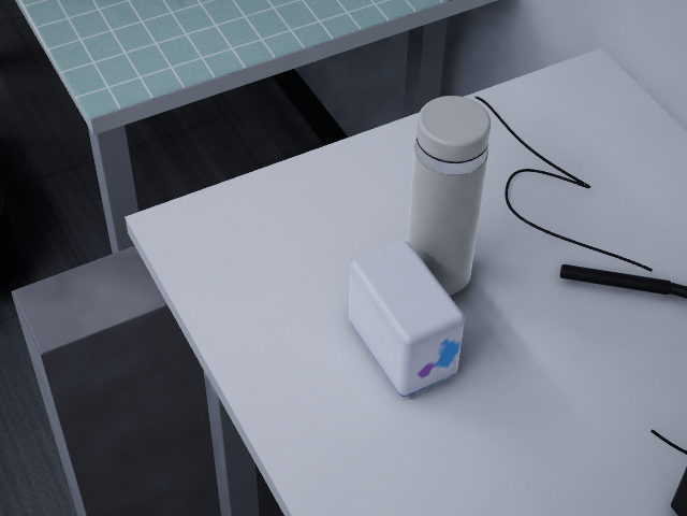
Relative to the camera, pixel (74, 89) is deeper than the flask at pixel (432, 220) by 1 foot.
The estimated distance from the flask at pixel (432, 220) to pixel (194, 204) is 1 foot.
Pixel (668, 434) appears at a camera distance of 4 feet.
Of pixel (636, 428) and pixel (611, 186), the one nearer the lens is pixel (636, 428).
